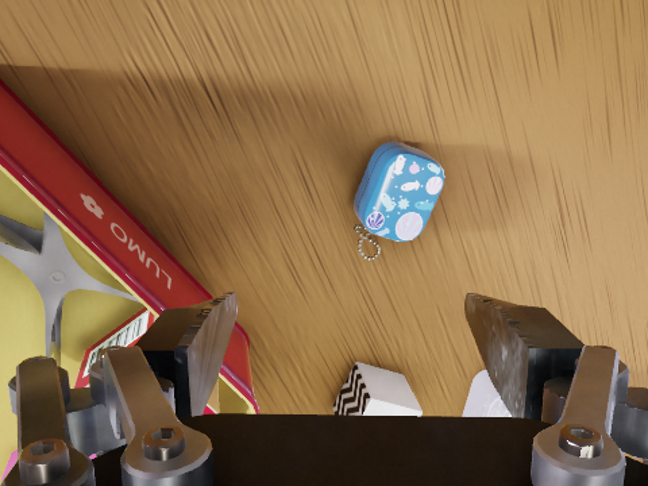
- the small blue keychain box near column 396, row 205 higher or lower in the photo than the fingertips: higher
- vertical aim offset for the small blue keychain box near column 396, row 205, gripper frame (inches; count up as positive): 0.7
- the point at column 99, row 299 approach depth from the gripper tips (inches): 2.9
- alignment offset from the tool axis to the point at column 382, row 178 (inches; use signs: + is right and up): (0.6, 1.2)
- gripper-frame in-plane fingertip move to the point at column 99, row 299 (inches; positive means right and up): (-4.4, -1.0)
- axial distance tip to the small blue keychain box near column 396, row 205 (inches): 3.0
